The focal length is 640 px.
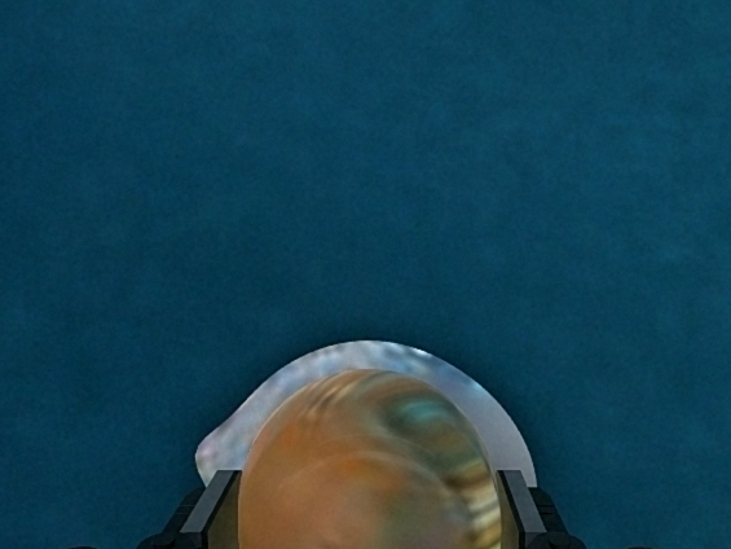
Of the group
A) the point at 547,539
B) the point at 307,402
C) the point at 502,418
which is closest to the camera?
the point at 547,539

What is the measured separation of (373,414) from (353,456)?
0.01 meters

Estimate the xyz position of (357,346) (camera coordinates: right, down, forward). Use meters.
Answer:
(-0.002, 0.023, 0.199)

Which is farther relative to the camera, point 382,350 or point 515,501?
point 382,350

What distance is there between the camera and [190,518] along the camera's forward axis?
6.33 inches

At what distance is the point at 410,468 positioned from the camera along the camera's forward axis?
0.15 m

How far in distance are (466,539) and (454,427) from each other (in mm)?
27

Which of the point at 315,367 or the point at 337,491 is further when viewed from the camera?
the point at 315,367

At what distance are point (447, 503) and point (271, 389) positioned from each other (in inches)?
2.78

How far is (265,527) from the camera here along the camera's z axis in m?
0.15

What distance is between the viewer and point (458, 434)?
163mm

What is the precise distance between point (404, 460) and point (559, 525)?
4.6cm

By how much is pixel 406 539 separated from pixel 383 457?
0.064 feet

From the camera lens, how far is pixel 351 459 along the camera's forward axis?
0.15 m

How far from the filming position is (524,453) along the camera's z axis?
195mm

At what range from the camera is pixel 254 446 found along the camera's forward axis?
0.596 ft

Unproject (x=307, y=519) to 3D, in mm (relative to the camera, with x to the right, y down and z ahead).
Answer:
(-14, 58, 153)

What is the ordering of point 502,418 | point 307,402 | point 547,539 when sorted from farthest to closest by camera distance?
point 502,418 > point 307,402 > point 547,539

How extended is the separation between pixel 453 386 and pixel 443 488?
0.05 meters

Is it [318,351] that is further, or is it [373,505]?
[318,351]

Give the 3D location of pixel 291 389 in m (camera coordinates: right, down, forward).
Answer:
(-0.023, 0.036, 0.199)

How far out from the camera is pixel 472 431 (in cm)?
17.7

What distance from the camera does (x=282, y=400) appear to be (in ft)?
0.65
